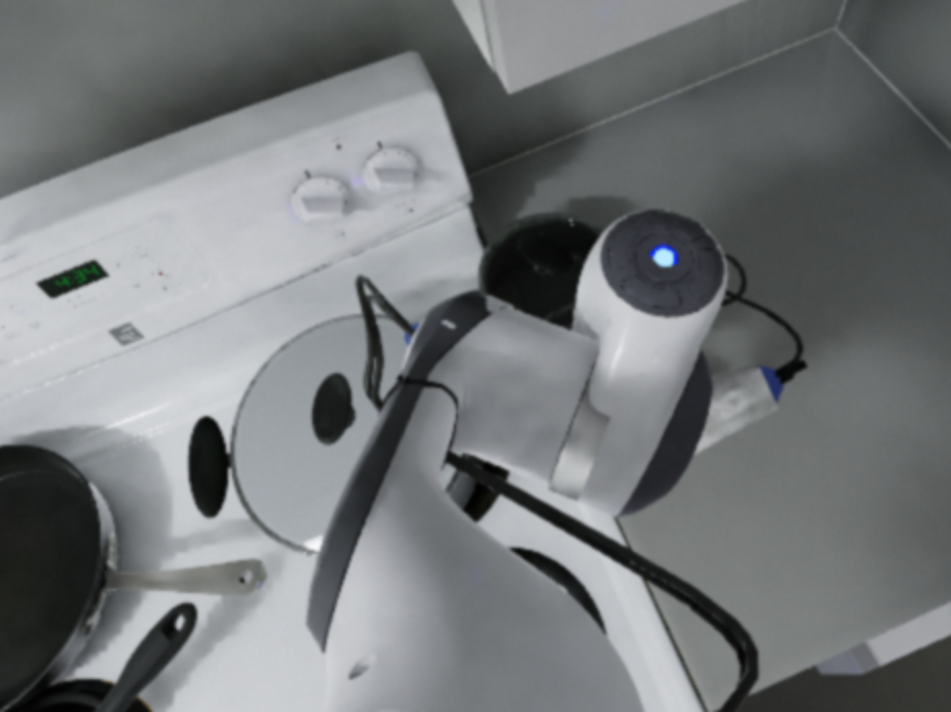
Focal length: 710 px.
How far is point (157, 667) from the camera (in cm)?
62.7
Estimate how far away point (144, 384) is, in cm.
80.7
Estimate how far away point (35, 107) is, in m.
0.63
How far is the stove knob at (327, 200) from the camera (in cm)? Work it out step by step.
True span ≈ 5.2 cm
Opposite edges: (292, 200), (349, 200)
Span in pixels = 349 − 292 = 57 px
Distance = focal length × true span ÷ span in pixels = 710 × 5.2 ÷ 57 = 64.8 cm
